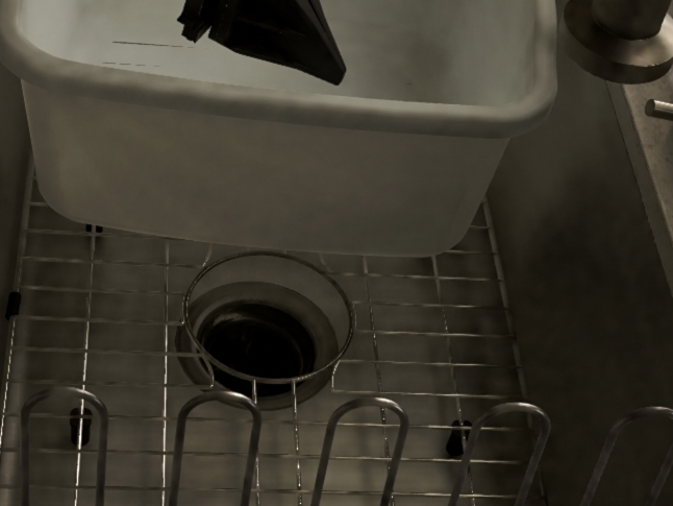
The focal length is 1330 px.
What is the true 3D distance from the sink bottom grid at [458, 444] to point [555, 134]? 22.9 cm
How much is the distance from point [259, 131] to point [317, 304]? 18.2 cm
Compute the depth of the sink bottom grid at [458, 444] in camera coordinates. 91.6 cm
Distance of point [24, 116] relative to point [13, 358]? 21.7 cm
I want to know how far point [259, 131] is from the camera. 87.0 cm
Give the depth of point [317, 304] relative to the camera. 100.5 cm
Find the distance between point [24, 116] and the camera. 103.9 cm
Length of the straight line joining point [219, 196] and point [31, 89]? 14.6 cm
